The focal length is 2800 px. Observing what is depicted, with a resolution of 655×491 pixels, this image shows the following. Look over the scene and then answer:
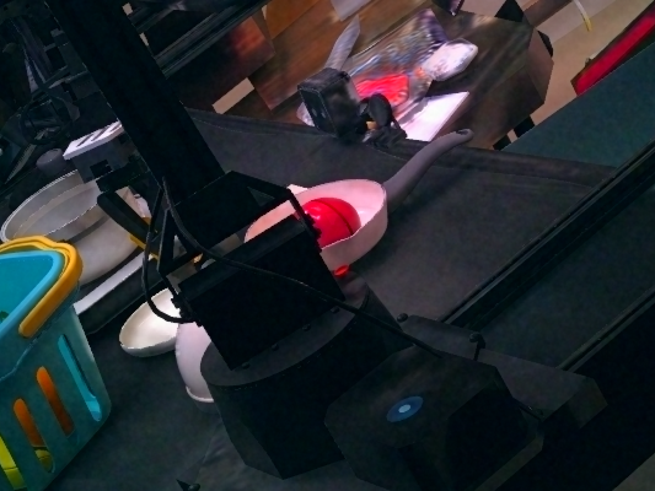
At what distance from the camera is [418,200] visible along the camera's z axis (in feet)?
7.17

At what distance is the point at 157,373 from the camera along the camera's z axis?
2.15m

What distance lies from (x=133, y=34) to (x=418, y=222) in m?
0.42

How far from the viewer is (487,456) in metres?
1.69

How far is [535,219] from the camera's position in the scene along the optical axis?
2.05 m

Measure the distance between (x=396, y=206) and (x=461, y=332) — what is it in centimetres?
31.0

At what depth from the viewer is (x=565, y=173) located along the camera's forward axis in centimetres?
209.3

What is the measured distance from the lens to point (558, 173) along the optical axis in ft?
6.89

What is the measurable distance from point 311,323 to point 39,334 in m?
0.30

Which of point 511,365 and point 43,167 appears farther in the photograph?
point 43,167

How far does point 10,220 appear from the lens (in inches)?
91.55

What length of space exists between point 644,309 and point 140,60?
36.2 centimetres

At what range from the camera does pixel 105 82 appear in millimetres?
1787

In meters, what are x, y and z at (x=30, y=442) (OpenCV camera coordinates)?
(-0.217, 0.144, 2.044)

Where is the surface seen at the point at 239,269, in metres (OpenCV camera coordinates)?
(-0.057, 0.015, 1.790)

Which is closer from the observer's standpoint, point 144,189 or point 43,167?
point 144,189

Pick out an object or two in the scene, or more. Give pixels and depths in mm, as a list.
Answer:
- toy tomato (344, 214): 2117 mm
- toy basket (27, 271): 2123 mm
